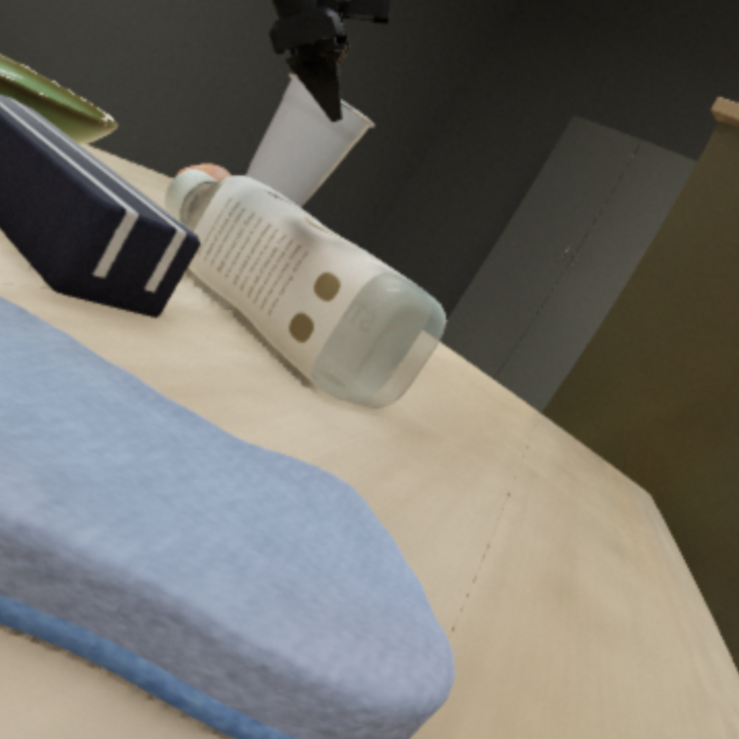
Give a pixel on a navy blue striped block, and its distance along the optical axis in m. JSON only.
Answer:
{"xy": [50, 182], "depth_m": 0.216}

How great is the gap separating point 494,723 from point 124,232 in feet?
0.580

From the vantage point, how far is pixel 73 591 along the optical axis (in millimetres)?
83

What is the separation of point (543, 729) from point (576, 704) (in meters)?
0.026

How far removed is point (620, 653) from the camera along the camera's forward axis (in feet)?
0.738

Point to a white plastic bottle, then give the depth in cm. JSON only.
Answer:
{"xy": [298, 312], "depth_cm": 29.5}

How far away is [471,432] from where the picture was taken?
0.419 m

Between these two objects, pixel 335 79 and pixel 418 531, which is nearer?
pixel 418 531

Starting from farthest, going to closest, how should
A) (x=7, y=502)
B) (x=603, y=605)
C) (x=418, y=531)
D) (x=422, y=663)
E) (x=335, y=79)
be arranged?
(x=335, y=79), (x=603, y=605), (x=418, y=531), (x=422, y=663), (x=7, y=502)

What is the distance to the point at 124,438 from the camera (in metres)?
0.114

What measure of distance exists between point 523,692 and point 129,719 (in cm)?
10.8

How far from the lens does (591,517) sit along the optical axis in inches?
16.18

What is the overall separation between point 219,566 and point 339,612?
0.070 feet

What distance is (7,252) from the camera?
213 millimetres

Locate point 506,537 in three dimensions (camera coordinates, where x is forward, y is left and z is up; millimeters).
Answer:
(268, -54, -65)

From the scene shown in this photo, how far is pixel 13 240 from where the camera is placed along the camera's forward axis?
223mm

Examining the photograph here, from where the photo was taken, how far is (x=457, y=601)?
18.6 cm

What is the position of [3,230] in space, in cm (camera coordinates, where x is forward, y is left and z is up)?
(22.7, 13.0, 5.0)

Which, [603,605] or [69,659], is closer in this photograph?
[69,659]
